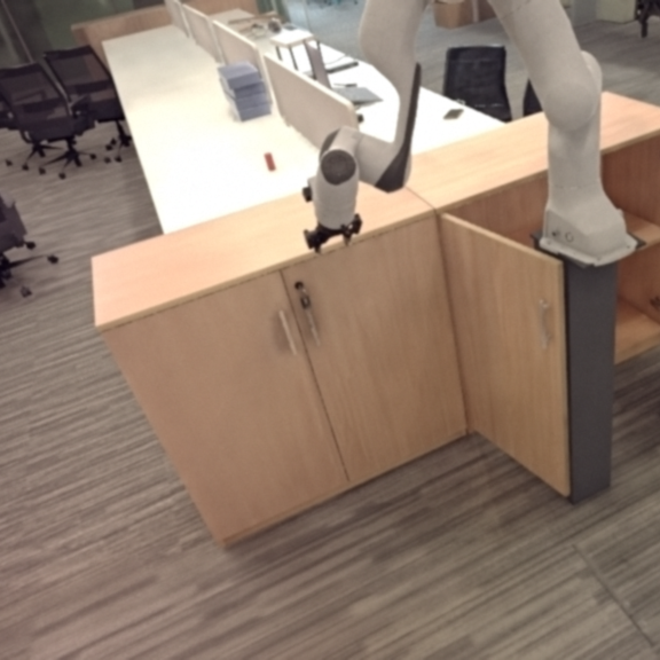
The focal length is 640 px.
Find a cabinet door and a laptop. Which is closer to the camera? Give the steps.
Cabinet door: at (258, 416), depth ~ 180.5 cm
Laptop: at (358, 92), depth ~ 320.8 cm
Comparison: 180.5 < 320.8
Closer: cabinet door
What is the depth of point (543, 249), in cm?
151.1
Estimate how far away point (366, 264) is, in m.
1.711
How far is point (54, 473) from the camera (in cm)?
241.5
